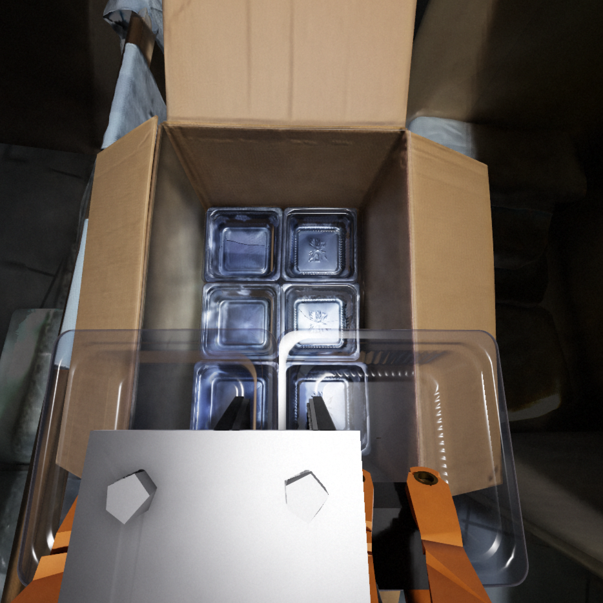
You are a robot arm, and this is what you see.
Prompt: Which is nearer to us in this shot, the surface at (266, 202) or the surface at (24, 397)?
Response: the surface at (266, 202)

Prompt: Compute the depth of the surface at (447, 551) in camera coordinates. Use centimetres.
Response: approximately 6.7 centimetres

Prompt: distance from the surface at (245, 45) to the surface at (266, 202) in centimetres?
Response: approximately 17.5 centimetres

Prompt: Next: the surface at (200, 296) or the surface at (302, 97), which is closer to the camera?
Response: the surface at (302, 97)

